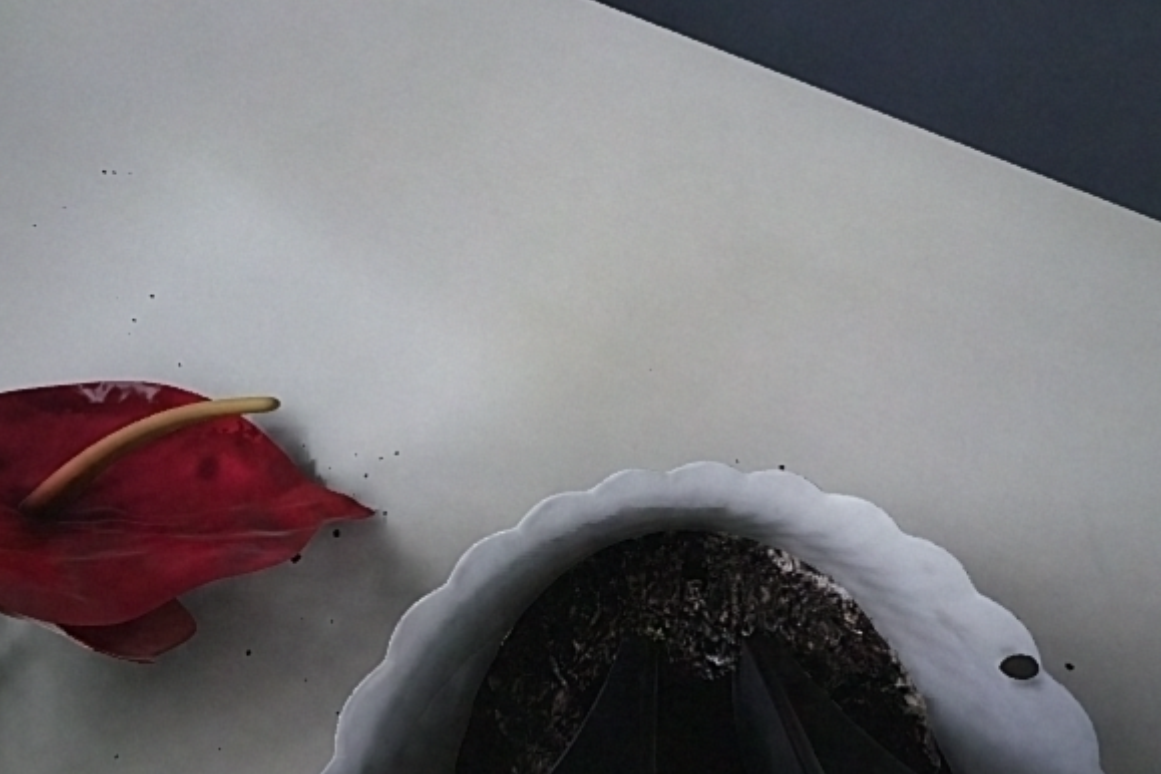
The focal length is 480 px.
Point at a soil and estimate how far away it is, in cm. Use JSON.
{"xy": [678, 642], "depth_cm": 10.5}
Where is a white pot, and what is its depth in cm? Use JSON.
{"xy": [398, 714], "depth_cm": 7.8}
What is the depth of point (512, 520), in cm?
16.5
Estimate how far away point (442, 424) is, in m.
0.174
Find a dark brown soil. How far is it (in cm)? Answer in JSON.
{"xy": [855, 618], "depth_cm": 10.4}
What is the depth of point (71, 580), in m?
0.097
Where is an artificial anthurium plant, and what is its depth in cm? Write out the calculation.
Position in the image: (181, 498)
Opposite edges: (122, 381), (122, 659)
Apparent size = 659 − 381 = 278 px
Physical size ≈ 7.7 cm
Distance = focal length × physical size ÷ apparent size = 480 × 7.7 ÷ 278 = 13.3 cm
